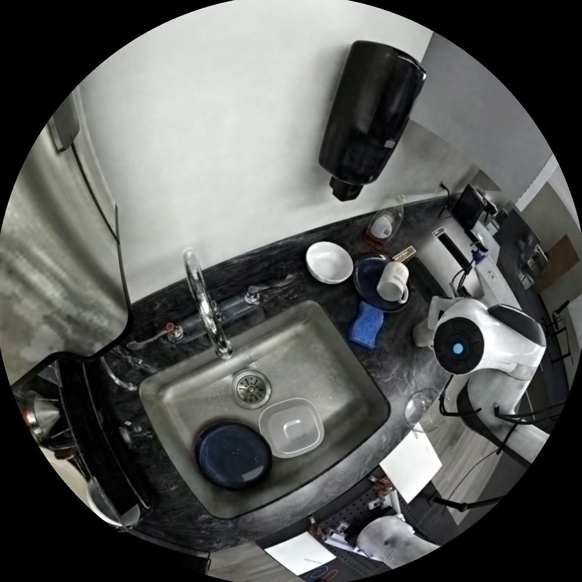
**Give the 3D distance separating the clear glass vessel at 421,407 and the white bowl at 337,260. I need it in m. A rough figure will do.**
0.47

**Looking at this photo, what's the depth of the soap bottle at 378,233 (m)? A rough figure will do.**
0.64

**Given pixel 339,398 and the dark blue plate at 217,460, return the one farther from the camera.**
pixel 339,398

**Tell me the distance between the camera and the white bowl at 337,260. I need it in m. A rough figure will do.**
0.61

